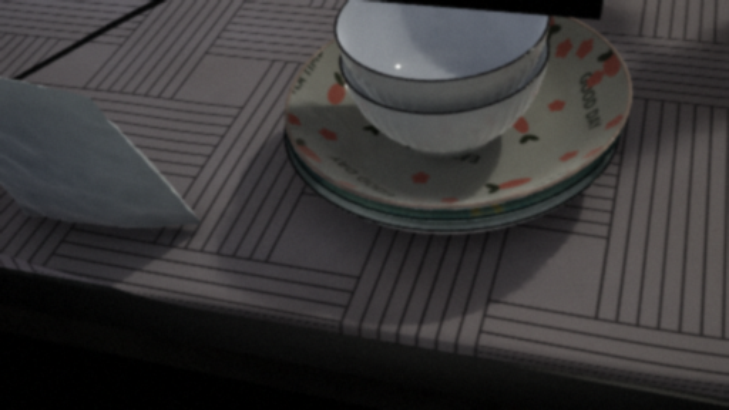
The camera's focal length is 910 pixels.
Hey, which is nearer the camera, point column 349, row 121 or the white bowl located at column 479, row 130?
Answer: white bowl located at column 479, row 130
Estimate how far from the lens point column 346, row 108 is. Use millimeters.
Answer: 563
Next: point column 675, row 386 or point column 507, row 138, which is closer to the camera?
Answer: point column 675, row 386
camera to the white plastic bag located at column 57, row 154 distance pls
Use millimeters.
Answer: 463
